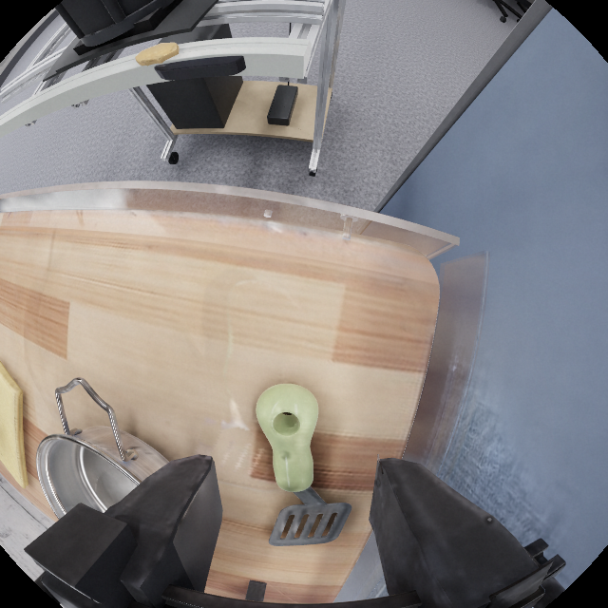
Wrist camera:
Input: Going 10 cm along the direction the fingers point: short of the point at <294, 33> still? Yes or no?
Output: no
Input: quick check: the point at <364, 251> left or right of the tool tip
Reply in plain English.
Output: The side of the gripper that the point at <364, 251> is on is the right.
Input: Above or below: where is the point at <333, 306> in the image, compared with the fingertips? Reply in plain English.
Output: In the image, the point at <333, 306> is above the fingertips.
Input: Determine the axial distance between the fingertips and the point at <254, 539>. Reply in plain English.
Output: For the fingertips to be even with the point at <254, 539>, the arm must advance 40 mm.
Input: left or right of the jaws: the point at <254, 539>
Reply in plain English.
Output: Relative to my fingers, the point at <254, 539> is on my left.
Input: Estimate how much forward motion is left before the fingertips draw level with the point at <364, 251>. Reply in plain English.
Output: The approach-axis offset between the TCP and the point at <364, 251> is 40 mm.
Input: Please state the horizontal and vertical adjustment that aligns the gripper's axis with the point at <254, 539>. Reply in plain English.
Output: Aligning the claw with the point at <254, 539> in the gripper frame takes 25 mm left and 71 mm down.
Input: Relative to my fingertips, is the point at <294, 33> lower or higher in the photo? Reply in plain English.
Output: In the photo, the point at <294, 33> appears higher than the fingertips.
